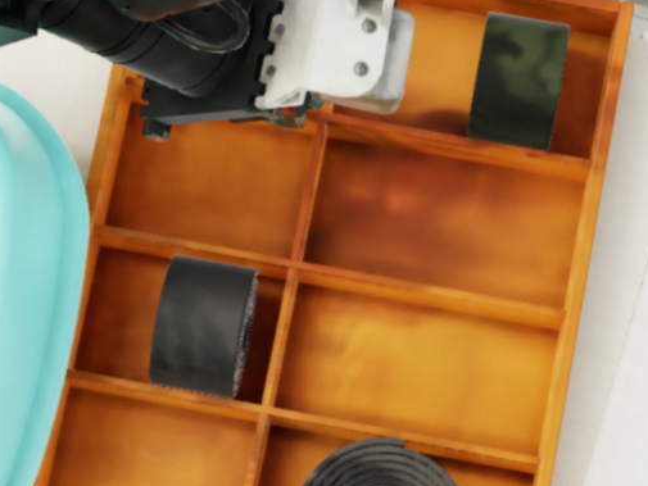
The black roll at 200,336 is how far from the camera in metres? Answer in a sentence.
It's about 1.24 metres away.
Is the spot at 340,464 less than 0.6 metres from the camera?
no
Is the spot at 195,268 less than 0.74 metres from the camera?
no
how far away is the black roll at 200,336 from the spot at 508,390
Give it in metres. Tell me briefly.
Around 0.16 metres.
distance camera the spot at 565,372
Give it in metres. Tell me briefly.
1.25 metres, roughly.
